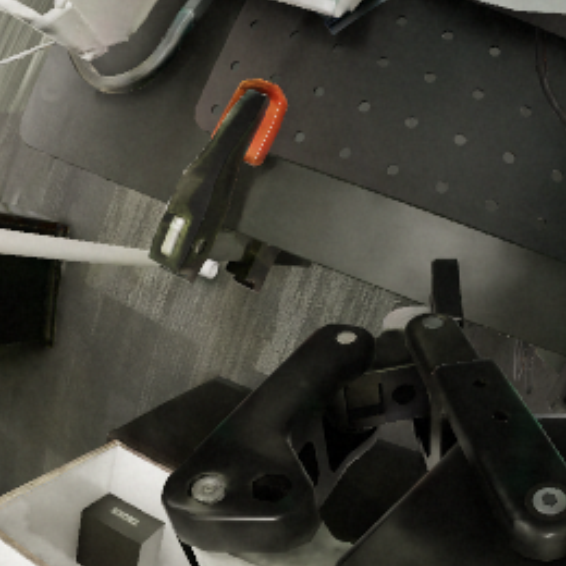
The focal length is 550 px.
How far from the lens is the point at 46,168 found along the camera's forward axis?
141.6cm

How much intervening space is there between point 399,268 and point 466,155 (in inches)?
2.57

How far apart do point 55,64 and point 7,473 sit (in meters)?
1.520

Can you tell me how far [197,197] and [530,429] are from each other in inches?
8.04

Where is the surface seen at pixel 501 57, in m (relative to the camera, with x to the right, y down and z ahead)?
(0.104, -0.113, 0.240)

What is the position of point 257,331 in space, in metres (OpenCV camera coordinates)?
(-0.058, 0.109, 1.236)

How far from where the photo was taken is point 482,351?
1.093 m

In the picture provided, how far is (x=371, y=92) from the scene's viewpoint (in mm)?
260

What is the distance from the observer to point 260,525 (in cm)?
7.2

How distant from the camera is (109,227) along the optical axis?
1.350 meters

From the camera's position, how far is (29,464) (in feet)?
4.770

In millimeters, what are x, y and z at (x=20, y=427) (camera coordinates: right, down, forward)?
(-785, 407, 1457)

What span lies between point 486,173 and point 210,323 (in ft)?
3.512

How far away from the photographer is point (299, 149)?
270 millimetres

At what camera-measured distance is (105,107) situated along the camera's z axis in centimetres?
32.2

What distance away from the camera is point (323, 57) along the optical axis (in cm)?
26.7
